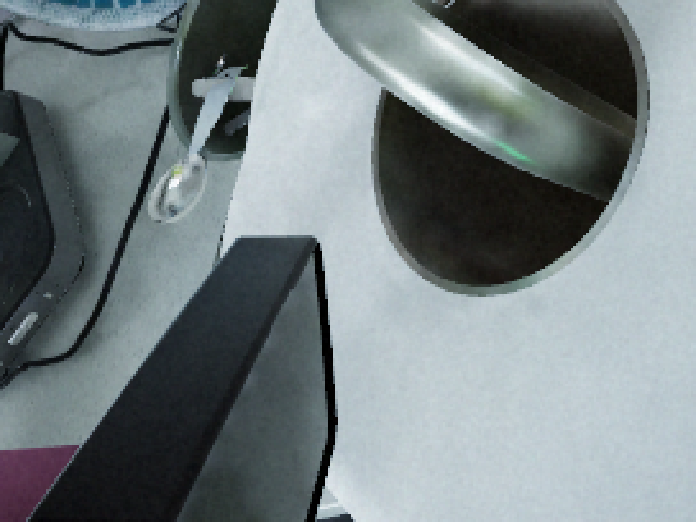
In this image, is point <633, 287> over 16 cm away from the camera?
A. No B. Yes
A
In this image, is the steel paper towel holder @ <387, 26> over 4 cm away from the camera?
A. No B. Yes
B
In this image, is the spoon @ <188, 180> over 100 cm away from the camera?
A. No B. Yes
A
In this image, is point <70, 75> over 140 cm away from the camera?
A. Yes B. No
B
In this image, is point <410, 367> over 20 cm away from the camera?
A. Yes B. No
B
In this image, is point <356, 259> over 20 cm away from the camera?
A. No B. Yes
A
